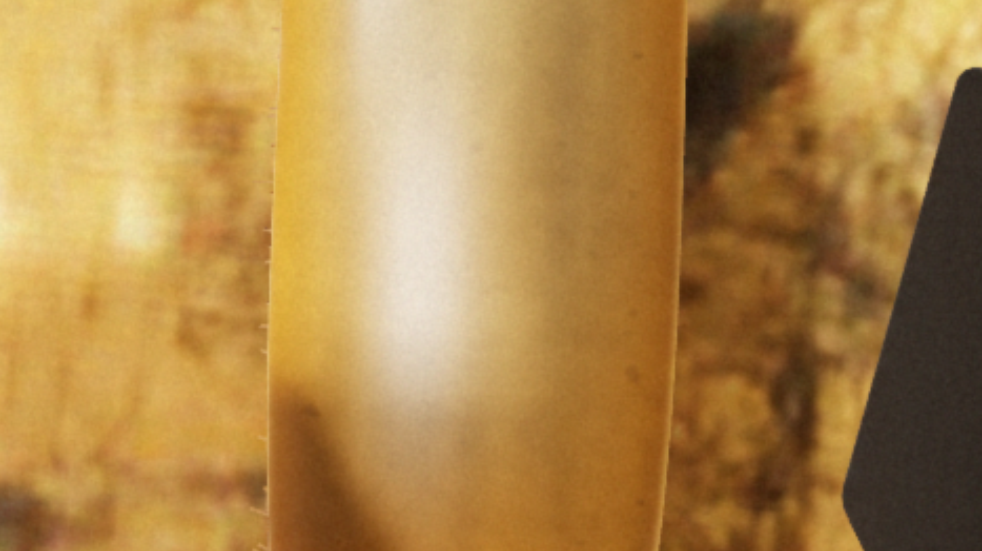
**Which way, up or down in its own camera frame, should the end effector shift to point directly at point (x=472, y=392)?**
Down.

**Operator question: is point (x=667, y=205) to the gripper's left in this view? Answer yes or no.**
No.

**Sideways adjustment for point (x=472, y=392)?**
10 mm right.

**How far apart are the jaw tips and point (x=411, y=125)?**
33 mm.

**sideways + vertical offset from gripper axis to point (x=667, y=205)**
25 mm right / 13 mm down.

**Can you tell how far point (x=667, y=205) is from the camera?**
95 mm.

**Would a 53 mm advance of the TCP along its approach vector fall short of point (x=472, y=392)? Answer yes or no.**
No.

